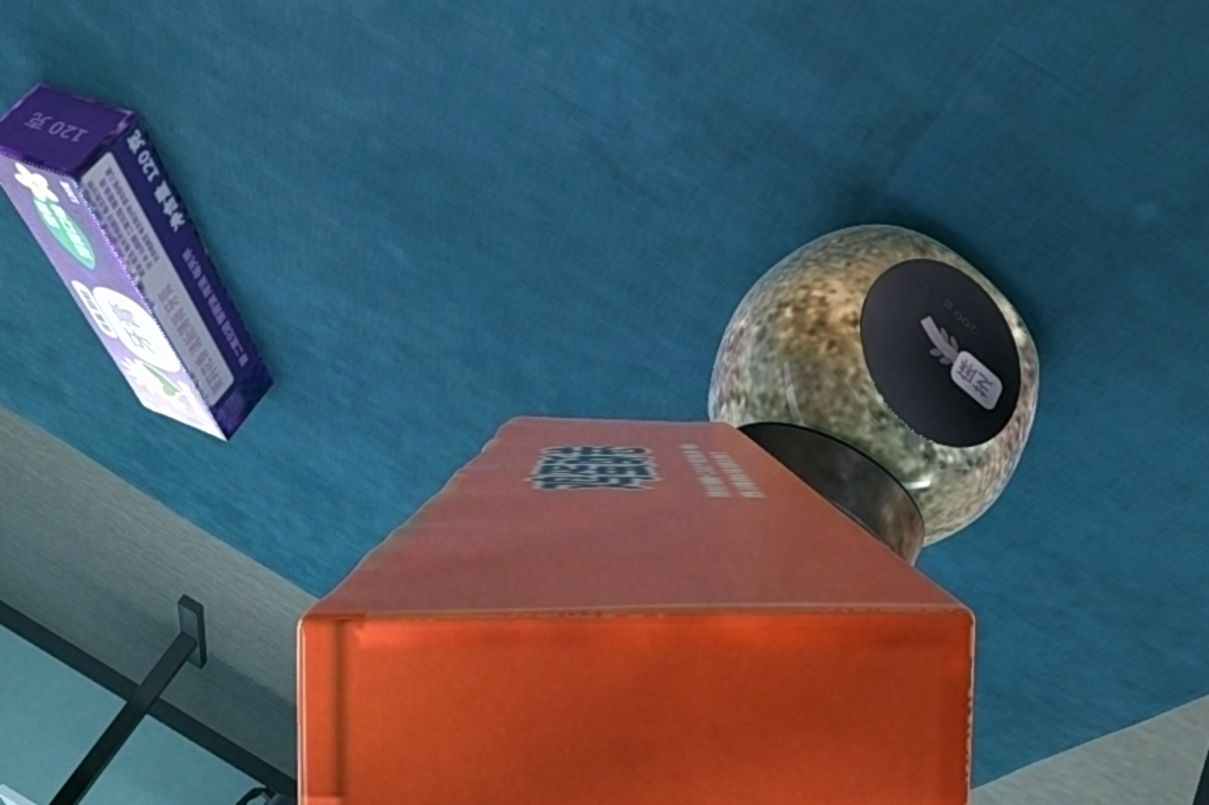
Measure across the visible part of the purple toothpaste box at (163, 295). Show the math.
Actual size ≈ 19.3 cm
Edges: (31, 89), (244, 421)
Size in pixels = √((244 − 31)² + (421 − 89)²) = 394 px
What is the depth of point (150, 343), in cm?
65.4
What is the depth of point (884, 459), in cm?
37.6
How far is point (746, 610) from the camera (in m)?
0.10
